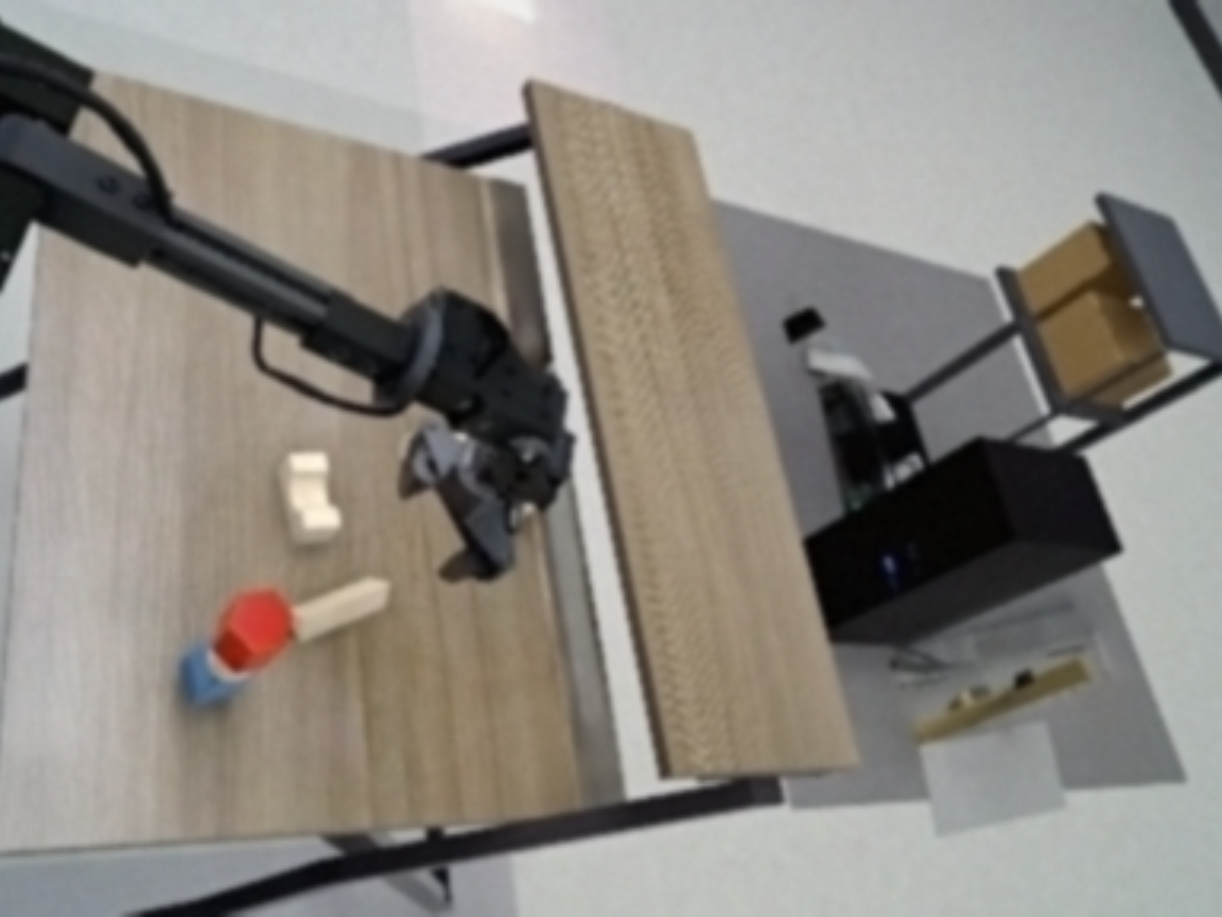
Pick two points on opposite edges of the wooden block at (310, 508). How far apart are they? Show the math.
Physical size ≈ 6.5 cm
Edge pixels: (299, 455), (318, 540)
Size in the image = √((318 − 299)² + (540 − 455)²) = 87 px
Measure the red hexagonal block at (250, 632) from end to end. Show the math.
Physical size ≈ 5.0 cm
Edge pixels: (225, 662), (280, 598)
Size in the image = √((280 − 225)² + (662 − 598)²) = 84 px
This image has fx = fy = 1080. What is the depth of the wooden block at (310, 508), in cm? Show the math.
Depth = focal length × physical size / size in the image = 1080 × 6.5 / 87 = 80.7 cm
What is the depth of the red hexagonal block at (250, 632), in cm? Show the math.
Depth = focal length × physical size / size in the image = 1080 × 5.0 / 84 = 64.3 cm
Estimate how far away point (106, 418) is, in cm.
78.2
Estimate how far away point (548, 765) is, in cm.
83.1
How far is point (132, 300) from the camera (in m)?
0.836
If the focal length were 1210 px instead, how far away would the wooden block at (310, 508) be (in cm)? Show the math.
Depth = focal length × physical size / size in the image = 1210 × 6.5 / 87 = 90.4 cm
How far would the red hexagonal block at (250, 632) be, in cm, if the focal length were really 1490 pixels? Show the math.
Depth = focal length × physical size / size in the image = 1490 × 5.0 / 84 = 88.7 cm
